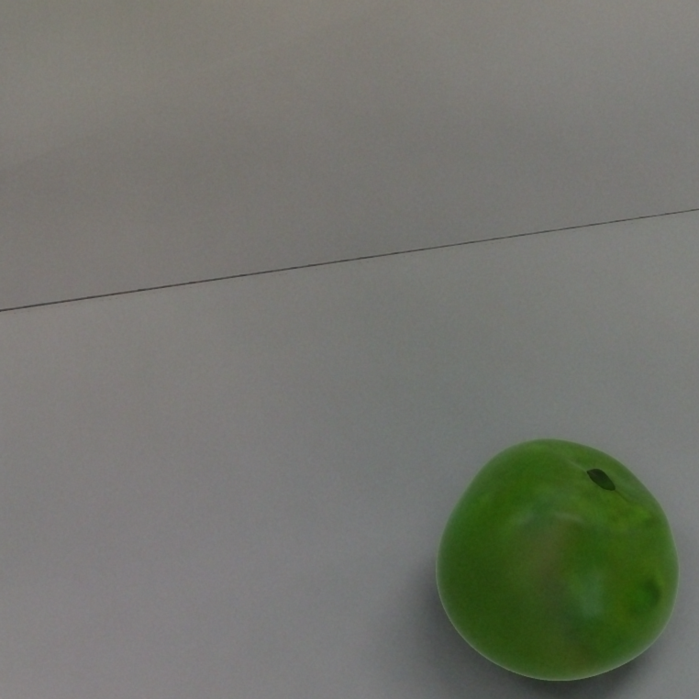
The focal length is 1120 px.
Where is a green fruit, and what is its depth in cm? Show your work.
Position in the image: (585, 552)
Edge pixels: (452, 509), (670, 618)
Apparent size = √((670 − 452)² + (618 − 509)²) = 244 px
Physical size ≈ 8.2 cm
Depth = focal length × physical size ÷ apparent size = 1120 × 8.2 ÷ 244 = 37.6 cm
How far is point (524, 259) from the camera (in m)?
0.566
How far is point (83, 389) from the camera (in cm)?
50.6
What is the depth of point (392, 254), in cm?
57.0
